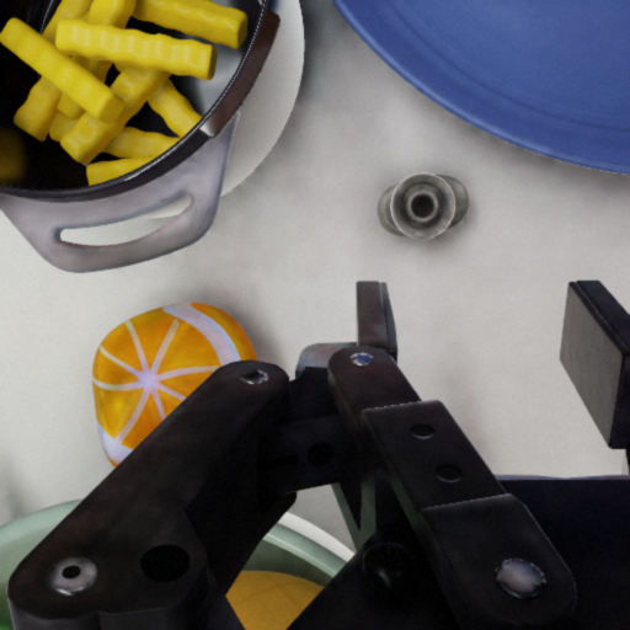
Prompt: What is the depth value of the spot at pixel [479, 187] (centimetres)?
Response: Close to 24.3 centimetres.

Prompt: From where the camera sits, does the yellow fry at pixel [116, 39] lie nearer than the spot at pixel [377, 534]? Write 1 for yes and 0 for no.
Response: 0

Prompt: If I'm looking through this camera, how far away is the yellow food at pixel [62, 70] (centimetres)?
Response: Depth: 22.8 centimetres.

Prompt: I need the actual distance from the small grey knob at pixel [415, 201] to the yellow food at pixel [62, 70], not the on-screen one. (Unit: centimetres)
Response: About 11.9 centimetres.

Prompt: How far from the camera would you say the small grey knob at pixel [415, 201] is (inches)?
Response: Roughly 9.3 inches.

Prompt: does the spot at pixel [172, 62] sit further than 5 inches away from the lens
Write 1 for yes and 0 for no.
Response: 1

